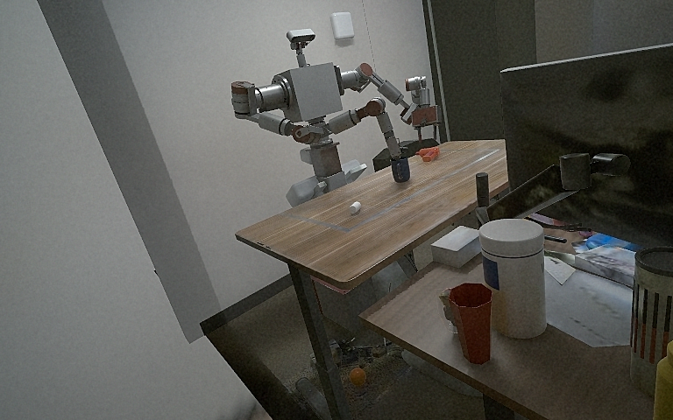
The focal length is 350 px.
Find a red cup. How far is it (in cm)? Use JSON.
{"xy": [477, 308], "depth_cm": 59.1}
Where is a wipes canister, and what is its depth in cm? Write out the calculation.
Location: (513, 305)
Endpoints: (510, 218), (514, 337)
Span in pixels = √((514 - 510)² + (337 - 218)²) = 119 px
Actual span ≈ 23.6 cm
Depth = focal length × actual span / span in pixels = 350 × 23.6 / 119 = 69.4 cm
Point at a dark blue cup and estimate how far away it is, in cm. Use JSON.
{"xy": [398, 167], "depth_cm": 150.9}
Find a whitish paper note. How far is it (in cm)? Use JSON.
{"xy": [559, 274], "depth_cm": 84.1}
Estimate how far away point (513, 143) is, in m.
0.859
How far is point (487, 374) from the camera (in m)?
0.627
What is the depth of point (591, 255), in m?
0.843
